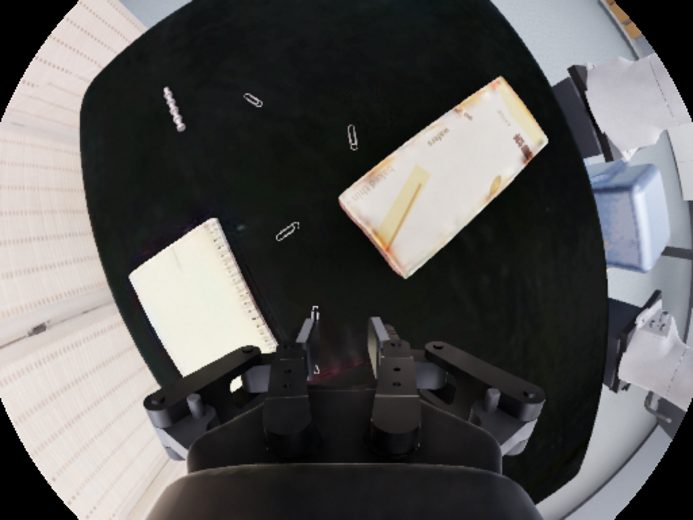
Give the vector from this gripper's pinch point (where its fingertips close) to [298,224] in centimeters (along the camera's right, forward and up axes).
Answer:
(-4.6, 10.2, 8.1)

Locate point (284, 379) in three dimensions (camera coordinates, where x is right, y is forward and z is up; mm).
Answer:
(-20, 74, -38)

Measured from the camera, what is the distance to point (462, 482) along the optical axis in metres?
0.020

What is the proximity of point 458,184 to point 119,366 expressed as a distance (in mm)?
692

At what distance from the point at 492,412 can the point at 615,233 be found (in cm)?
62.1

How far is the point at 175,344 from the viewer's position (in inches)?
10.17

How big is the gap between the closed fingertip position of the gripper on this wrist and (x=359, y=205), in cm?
10.6

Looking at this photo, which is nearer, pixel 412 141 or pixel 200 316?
pixel 412 141

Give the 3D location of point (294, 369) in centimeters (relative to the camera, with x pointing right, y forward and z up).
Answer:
(-1.8, 8.1, -3.7)

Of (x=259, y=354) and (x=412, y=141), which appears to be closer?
(x=259, y=354)

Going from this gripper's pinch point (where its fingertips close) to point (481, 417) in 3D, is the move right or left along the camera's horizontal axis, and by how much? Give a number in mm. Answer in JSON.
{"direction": "right", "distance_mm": 45}

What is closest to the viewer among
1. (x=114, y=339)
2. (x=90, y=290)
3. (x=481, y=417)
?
(x=481, y=417)

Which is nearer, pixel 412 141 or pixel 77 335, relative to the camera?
pixel 412 141

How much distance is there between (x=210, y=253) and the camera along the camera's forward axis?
0.807ft

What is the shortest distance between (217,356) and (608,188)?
76.0 centimetres

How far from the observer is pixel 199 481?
0.020 metres

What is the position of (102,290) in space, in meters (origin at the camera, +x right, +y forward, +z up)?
(-0.505, 0.357, -0.063)

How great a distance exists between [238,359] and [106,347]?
535mm

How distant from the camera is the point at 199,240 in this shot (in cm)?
24.4

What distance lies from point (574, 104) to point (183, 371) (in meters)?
0.715

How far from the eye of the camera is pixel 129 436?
34.9 centimetres

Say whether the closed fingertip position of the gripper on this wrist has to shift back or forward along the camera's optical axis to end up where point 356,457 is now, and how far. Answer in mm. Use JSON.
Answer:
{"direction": "back", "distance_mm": 100}

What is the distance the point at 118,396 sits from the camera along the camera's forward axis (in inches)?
13.86

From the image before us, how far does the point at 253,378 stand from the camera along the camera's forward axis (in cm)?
9.9

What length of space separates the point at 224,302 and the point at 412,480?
27.2 centimetres

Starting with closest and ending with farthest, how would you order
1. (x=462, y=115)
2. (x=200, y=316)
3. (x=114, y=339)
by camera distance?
(x=462, y=115) < (x=200, y=316) < (x=114, y=339)

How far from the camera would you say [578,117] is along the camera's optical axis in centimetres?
25.5
